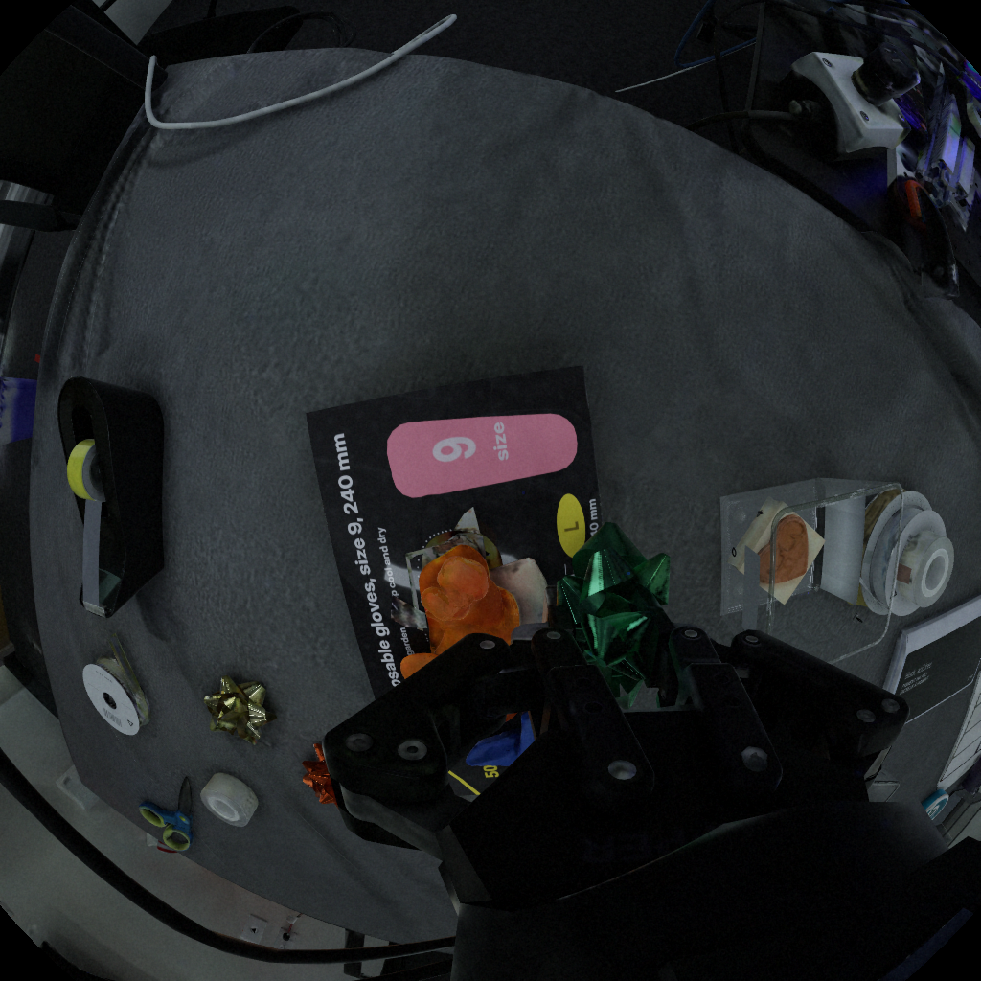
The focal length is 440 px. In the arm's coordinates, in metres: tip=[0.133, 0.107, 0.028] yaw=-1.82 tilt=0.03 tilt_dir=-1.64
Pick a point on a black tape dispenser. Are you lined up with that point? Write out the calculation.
Black tape dispenser: at (125, 478)
Going straight down, the gripper lands at: (579, 573)
Gap right in the picture ≈ -0.278 m
Gap up in the picture ≈ 0.035 m
Picture right, in the arm's axes = (cos(yaw), sin(yaw)) = (cos(-1.82), sin(-1.82)) = (-0.247, -0.969)
Picture up, in the arm's axes = (-sin(yaw), cos(yaw)) = (0.969, -0.247)
Move = gap right × picture right + gap up × picture up = -0.278 × (-0.247, -0.969) + 0.035 × (0.969, -0.247) = (0.103, 0.261) m
Goal = tip + move = (0.133, 0.107) + (0.103, 0.261) = (0.236, 0.368) m
Length of the move = √(0.103² + 0.261²) = 0.281 m
Lined up (within 0.02 m)? 0.281 ≥ 0.02, so no
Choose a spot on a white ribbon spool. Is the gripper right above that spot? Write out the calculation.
White ribbon spool: at (117, 698)
Going straight down, the gripper lands at: (579, 573)
Gap right in the picture ≈ -0.392 m
Gap up in the picture ≈ -0.180 m
Picture right, in the arm's axes = (cos(yaw), sin(yaw)) = (cos(-1.82), sin(-1.82)) = (-0.247, -0.969)
Picture up, in the arm's axes = (-sin(yaw), cos(yaw)) = (0.969, -0.247)
Move = gap right × picture right + gap up × picture up = -0.392 × (-0.247, -0.969) + (-0.180) × (0.969, -0.247) = (-0.078, 0.424) m
Goal = tip + move = (0.133, 0.107) + (-0.078, 0.424) = (0.055, 0.531) m
Length of the move = √((-0.078)² + 0.424²) = 0.431 m
Lined up (within 0.02 m)? 0.431 ≥ 0.02, so no
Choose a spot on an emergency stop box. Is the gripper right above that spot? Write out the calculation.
Emergency stop box: at (832, 134)
Going straight down, the gripper lands at: (579, 573)
Gap right in the picture ≈ 0.200 m
Gap up in the picture ≈ 0.304 m
Picture right, in the arm's axes = (cos(yaw), sin(yaw)) = (cos(-1.82), sin(-1.82)) = (-0.247, -0.969)
Picture up, in the arm's axes = (-sin(yaw), cos(yaw)) = (0.969, -0.247)
Move = gap right × picture right + gap up × picture up = 0.200 × (-0.247, -0.969) + 0.304 × (0.969, -0.247) = (0.245, -0.269) m
Goal = tip + move = (0.133, 0.107) + (0.245, -0.269) = (0.378, -0.162) m
Length of the move = √(0.245² + (-0.269)²) = 0.364 m
Lined up (within 0.02 m)? 0.364 ≥ 0.02, so no
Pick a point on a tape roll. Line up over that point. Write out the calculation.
Tape roll: at (84, 455)
Going straight down, the gripper lands at: (579, 573)
Gap right in the picture ≈ -0.296 m
Gap up in the picture ≈ 0.054 m
Picture right, in the arm's axes = (cos(yaw), sin(yaw)) = (cos(-1.82), sin(-1.82)) = (-0.247, -0.969)
Picture up, in the arm's axes = (-sin(yaw), cos(yaw)) = (0.969, -0.247)
Move = gap right × picture right + gap up × picture up = -0.296 × (-0.247, -0.969) + 0.054 × (0.969, -0.247) = (0.125, 0.273) m
Goal = tip + move = (0.133, 0.107) + (0.125, 0.273) = (0.258, 0.380) m
Length of the move = √(0.125² + 0.273²) = 0.300 m
Lined up to begin with (within 0.02 m)? 0.300 ≥ 0.02, so no
